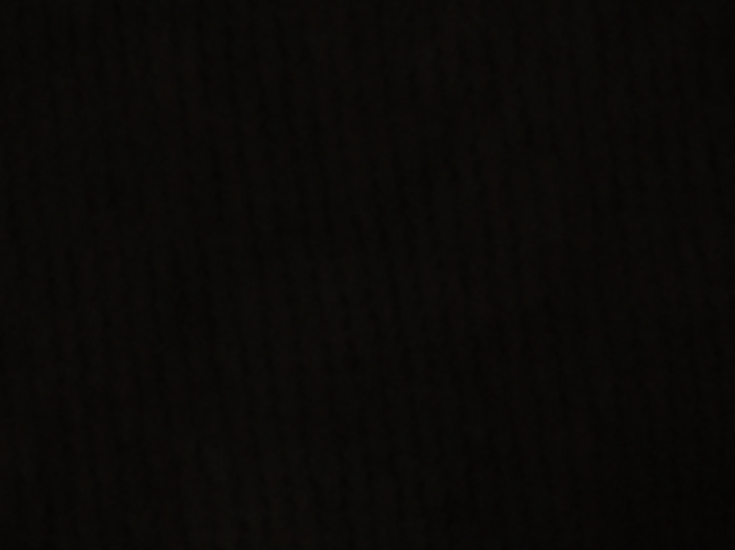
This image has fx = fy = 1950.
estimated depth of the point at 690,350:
2.5 in.
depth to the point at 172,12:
2.4 in.
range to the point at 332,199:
2.4 in.
